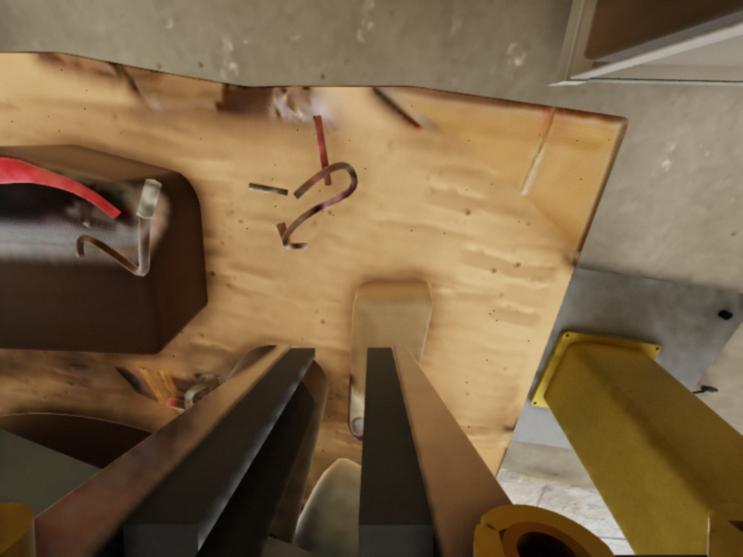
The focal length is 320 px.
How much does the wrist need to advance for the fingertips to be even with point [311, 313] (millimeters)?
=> 65 millimeters along the approach axis.
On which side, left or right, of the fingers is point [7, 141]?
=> Left, judging by the image.
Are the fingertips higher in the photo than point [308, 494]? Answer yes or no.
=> Yes.
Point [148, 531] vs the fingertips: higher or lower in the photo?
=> Point [148, 531] is lower in the photo.
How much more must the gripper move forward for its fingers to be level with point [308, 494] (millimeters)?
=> 119 millimeters or so.
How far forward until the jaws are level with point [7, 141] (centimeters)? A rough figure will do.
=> Close to 4 centimeters.
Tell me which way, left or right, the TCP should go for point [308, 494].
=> Left!
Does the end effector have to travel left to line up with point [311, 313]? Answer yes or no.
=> Yes
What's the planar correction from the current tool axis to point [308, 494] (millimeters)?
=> Move 35 millimeters left and 125 millimeters down.
